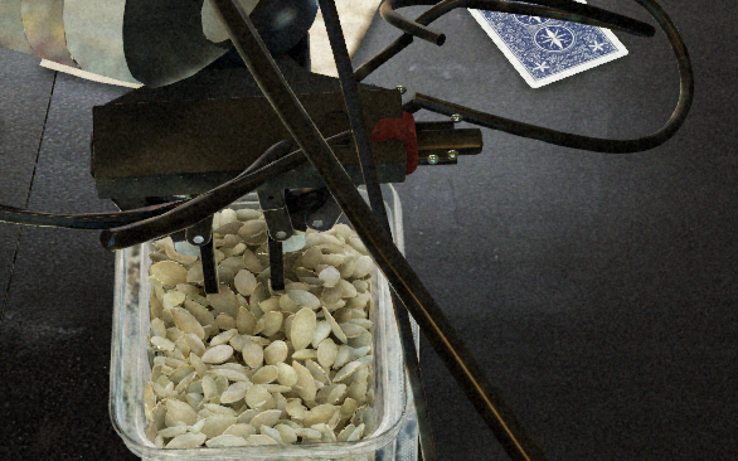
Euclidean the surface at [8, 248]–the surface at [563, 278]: 0.3 meters
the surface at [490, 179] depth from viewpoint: 1.4 meters
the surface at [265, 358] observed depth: 1.3 meters
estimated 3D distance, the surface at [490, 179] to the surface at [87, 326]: 0.2 meters
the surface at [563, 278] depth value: 1.4 meters
